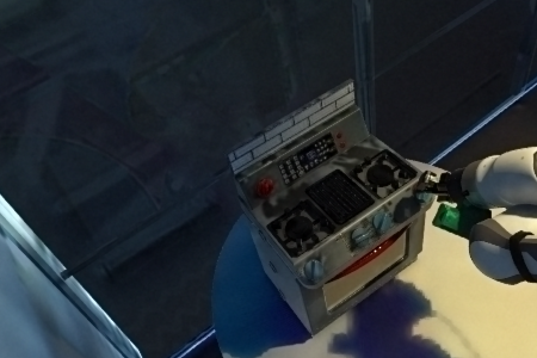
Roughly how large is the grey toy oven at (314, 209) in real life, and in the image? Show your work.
Actual span ≈ 42.7 cm
Edges: (257, 252), (395, 151)
Span in the image = √((395 − 257)² + (252 − 151)²) = 171 px
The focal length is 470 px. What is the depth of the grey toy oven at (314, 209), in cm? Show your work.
Depth = focal length × actual span ÷ span in the image = 470 × 42.7 ÷ 171 = 117.4 cm
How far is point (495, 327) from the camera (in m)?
1.138
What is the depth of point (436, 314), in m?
1.188
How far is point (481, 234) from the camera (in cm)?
70.7
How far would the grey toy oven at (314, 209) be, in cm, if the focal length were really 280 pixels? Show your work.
Depth = focal length × actual span ÷ span in the image = 280 × 42.7 ÷ 171 = 69.9 cm
